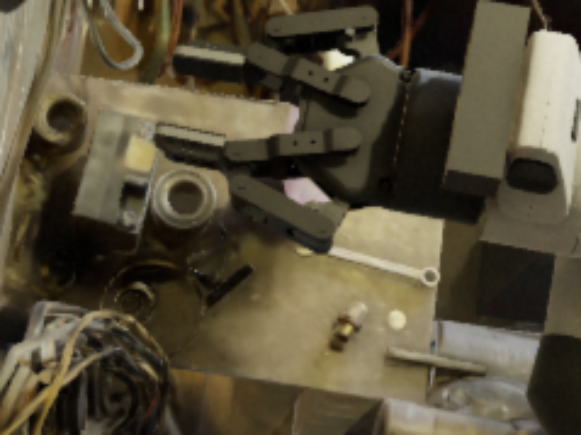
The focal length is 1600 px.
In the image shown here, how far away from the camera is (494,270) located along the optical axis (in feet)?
7.631

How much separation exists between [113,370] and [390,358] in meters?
0.277

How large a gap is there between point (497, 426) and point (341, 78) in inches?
29.91

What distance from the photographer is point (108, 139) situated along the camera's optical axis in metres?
1.534

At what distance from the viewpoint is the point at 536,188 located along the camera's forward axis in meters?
0.783

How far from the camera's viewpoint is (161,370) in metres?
1.567

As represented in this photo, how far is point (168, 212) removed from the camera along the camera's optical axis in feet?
5.231

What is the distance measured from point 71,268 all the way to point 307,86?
2.575 feet

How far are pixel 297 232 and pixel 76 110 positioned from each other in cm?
82.9

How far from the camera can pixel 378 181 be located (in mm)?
824

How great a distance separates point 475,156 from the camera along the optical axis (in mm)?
757

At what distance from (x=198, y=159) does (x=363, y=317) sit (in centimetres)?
79.4

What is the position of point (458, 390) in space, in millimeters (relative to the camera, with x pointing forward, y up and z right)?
(1592, -169, 163)

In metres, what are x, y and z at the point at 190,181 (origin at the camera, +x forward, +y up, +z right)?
(1.606, 0.037, -0.100)

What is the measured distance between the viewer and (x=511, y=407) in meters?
1.596

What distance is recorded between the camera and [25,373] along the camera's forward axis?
1.334 meters

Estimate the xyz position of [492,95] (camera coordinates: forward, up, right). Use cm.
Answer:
(76.8, 5.7, 9.4)

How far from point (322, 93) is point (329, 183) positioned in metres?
0.049
